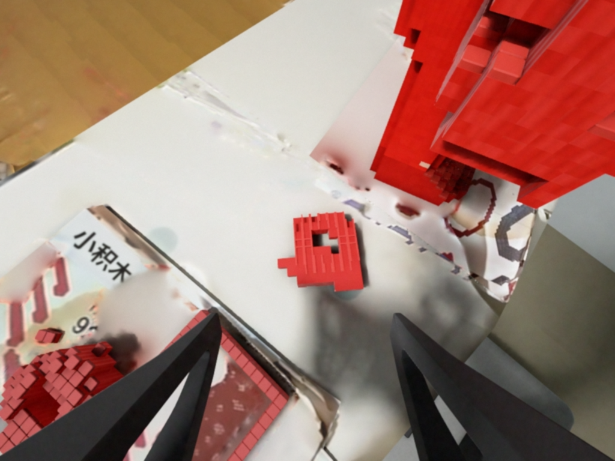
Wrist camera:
(1) I want the depth gap: how far behind point (93, 374) is point (2, 324)?
Solution: Around 32 millimeters.
(2) checking depth order, point (63, 367) or the loose red brick @ (43, 335) nearer the camera?
Solution: Point (63, 367).
(3) Camera distance of point (557, 253)?
Solution: Around 960 millimeters.
(4) distance from camera to point (346, 148)?
Solution: Around 258 millimeters.
